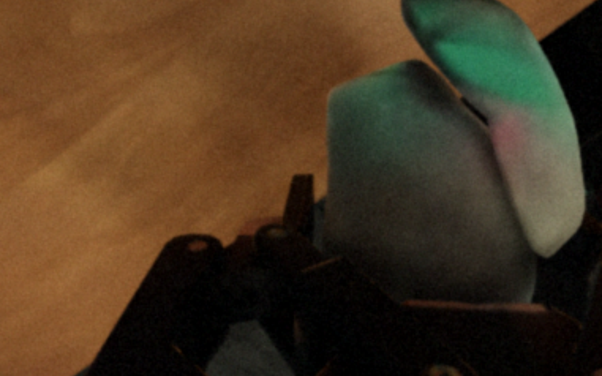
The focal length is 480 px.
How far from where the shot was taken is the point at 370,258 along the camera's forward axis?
4.66 inches

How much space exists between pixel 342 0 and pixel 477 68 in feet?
0.646

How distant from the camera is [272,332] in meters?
0.122

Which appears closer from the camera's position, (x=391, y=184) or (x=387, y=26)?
(x=391, y=184)

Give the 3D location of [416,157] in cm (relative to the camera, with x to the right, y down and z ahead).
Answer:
(2.8, -0.8, 11.6)

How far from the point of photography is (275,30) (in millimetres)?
297

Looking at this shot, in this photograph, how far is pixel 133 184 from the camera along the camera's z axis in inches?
13.35

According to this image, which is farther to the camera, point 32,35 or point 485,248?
point 32,35

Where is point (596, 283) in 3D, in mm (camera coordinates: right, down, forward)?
(59, 19, 94)

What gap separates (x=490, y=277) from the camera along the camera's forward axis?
112mm

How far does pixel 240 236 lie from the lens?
130 mm

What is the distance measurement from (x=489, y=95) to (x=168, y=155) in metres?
0.256

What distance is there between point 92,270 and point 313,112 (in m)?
0.204

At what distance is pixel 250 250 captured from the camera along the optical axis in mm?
124

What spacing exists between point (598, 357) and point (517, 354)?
0.013 m

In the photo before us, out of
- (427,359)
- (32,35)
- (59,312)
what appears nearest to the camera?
(427,359)

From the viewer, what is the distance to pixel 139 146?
0.326 meters
